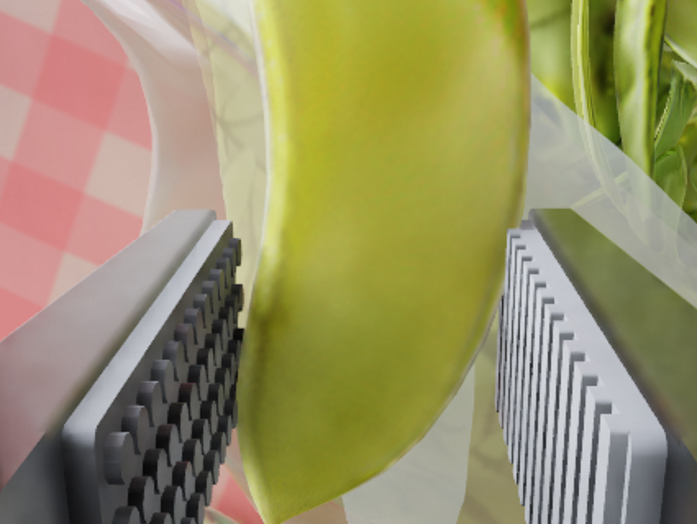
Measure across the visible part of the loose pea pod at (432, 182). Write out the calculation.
Physical span ≈ 2.7 cm
Endpoints: (265, 186), (526, 181)
Apparent span = √((526 − 265)² + (186 − 181)²) = 261 px
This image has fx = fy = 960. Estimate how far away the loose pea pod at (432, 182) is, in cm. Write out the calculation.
Distance = focal length × physical span / apparent span = 960 × 2.7 / 261 = 9.9 cm
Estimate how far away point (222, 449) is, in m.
0.093
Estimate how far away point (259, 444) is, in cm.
10.4
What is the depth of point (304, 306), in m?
0.100
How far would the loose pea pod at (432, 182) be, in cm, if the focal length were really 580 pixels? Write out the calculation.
Distance = focal length × physical span / apparent span = 580 × 2.7 / 261 = 6.0 cm
